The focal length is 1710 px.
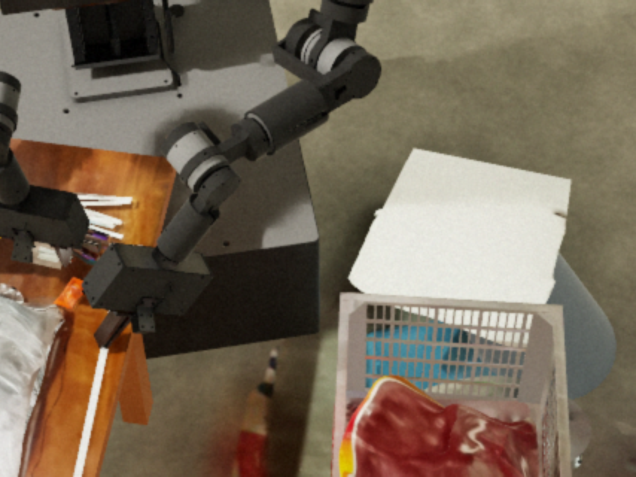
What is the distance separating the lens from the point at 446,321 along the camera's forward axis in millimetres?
2610

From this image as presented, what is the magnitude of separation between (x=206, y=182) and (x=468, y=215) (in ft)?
2.173

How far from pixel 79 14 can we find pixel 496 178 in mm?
723

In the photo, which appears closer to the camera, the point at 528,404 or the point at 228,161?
the point at 228,161

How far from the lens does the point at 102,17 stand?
2.770 meters

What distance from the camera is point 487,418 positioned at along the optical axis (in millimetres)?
2319

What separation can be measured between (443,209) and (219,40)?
0.490 meters

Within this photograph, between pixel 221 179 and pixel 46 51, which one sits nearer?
pixel 221 179

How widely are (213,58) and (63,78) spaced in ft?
0.826

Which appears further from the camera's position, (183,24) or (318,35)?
(183,24)

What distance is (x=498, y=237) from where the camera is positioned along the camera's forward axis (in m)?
2.709

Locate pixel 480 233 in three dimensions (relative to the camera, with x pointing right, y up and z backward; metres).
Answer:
(0.257, 0.008, -2.713)

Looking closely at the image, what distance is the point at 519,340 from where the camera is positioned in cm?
256.5

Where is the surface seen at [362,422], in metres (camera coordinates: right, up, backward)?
(0.060, -0.247, -2.301)

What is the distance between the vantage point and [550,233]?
2720mm

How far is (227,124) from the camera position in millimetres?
2789

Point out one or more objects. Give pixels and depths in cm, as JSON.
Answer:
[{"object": "orange packet", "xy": [67, 297], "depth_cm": 241.4}, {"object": "plastic crate", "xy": [355, 370], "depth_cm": 265.7}, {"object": "white strip", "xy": [97, 389], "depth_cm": 233.2}]

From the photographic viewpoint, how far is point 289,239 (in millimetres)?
2656
